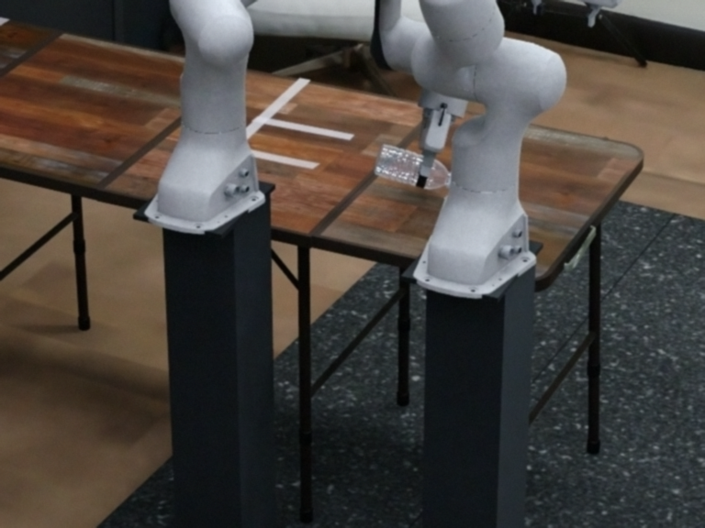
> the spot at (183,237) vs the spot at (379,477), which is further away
spot at (379,477)
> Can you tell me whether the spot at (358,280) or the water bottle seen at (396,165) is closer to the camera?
water bottle seen at (396,165)
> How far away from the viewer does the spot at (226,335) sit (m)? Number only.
4.22
